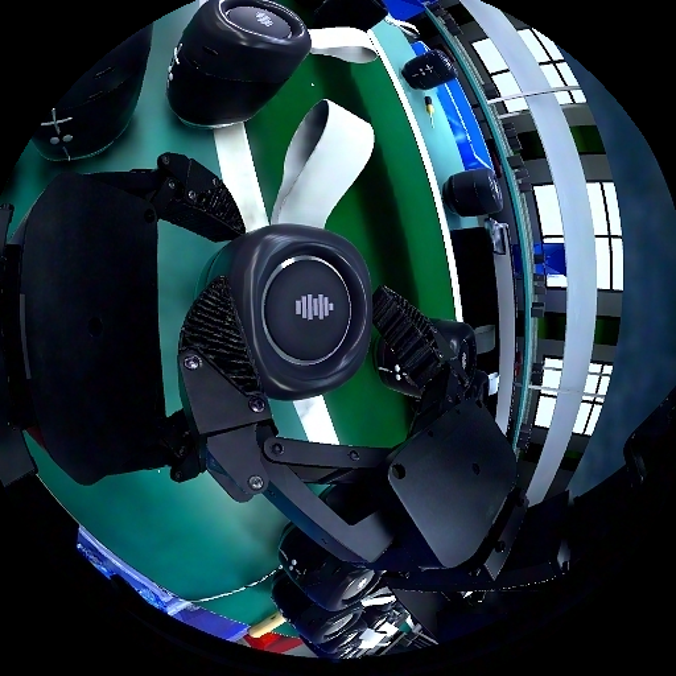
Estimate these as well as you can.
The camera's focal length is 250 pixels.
Input: Estimate the true distance between the black speaker at <291, 275> and pixel <464, 511>.
Output: 13.5 cm.
Input: From where the camera stands, is the black speaker at <291, 275> or pixel <239, 588> closer?
Output: The black speaker at <291, 275>.
Input: Depth of pixel <405, 203> from the viewer?
Output: 43.3 cm.
Input: From where this photo was taken, how far away is pixel <441, 182>?
Output: 53.4 cm.
Input: Tell me the distance from the viewpoint to pixel <464, 511>.
Output: 6.2 cm.
Input: Along the viewing direction, how far away is pixel <300, 280>?
Output: 13.8 cm.
Input: How far does the camera sit from pixel <255, 252>?
Output: 11.4 cm.
Input: Work out how far pixel <448, 399> is from the camera's viewpoint.
Output: 12.2 cm.
